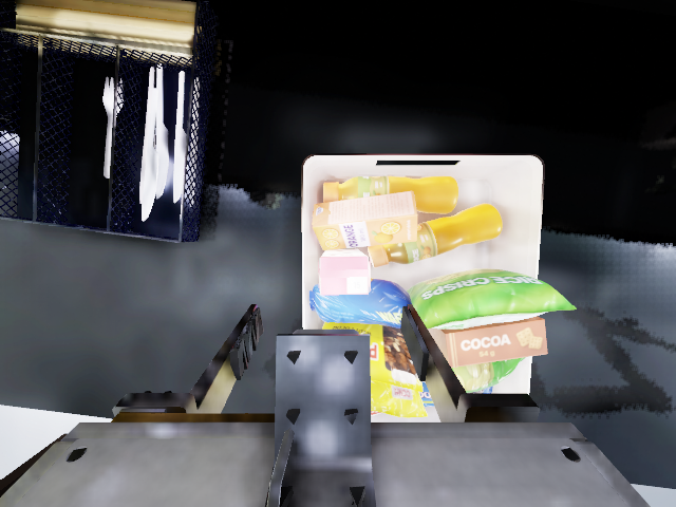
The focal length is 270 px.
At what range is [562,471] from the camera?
7.4 centimetres

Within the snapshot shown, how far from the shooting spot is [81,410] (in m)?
0.397

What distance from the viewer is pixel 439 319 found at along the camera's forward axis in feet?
0.791

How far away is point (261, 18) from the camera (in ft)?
1.173

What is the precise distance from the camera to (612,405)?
0.399 m

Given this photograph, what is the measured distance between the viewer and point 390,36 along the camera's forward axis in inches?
14.16

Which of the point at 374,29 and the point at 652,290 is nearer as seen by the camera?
the point at 374,29

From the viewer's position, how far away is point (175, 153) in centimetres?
36.2

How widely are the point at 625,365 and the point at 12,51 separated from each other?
944mm

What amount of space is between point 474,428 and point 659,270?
0.514 metres

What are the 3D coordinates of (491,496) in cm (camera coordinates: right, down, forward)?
(3.9, 6.2, 6.8)

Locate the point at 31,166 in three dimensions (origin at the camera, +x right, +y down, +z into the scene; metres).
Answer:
(-0.418, -0.119, 0.364)

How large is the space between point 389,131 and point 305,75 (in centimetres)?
13.6

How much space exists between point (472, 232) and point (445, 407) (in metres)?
0.257

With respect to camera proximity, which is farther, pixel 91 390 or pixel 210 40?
pixel 91 390

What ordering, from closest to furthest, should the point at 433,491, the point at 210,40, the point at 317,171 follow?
the point at 433,491 → the point at 317,171 → the point at 210,40

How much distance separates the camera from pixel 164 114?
0.360m
